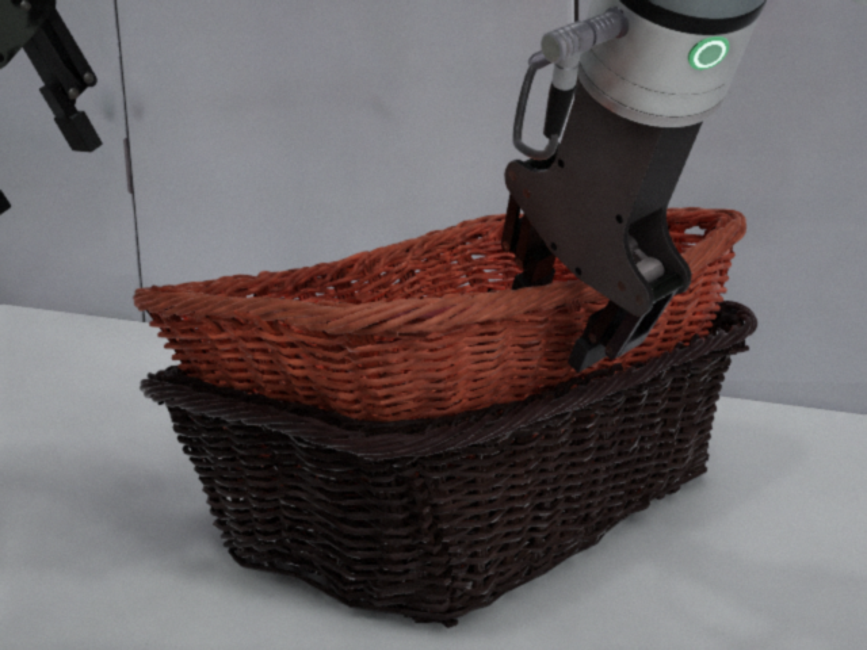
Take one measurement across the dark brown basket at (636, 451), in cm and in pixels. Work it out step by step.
Physical span ≈ 27.1 cm
Edge pixels: (208, 508), (706, 450)
Span in pixels = √((706 − 208)² + (508 − 450)²) = 501 px
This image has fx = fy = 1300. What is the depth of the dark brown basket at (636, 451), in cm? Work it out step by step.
Depth = focal length × physical span / span in pixels = 1300 × 27.1 / 501 = 70.3 cm
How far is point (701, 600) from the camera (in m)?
0.59
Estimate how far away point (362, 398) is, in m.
0.54
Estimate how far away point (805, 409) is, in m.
0.84
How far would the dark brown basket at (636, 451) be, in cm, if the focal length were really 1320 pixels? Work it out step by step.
Depth = focal length × physical span / span in pixels = 1320 × 27.1 / 501 = 71.4 cm
